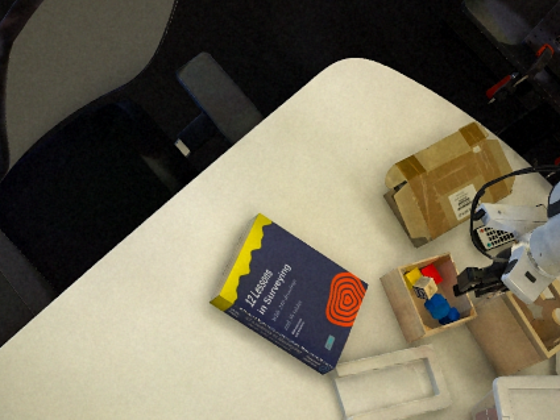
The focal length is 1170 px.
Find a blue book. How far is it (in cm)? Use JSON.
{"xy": [258, 271], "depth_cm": 201.7}
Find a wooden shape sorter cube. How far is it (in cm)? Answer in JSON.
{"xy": [498, 320], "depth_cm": 215.6}
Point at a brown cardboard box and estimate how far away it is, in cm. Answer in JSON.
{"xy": [452, 165], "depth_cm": 228.4}
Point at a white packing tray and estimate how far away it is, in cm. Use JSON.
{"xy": [361, 399], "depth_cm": 204.5}
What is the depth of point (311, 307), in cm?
203.5
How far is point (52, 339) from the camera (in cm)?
185.4
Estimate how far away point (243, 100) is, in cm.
238.6
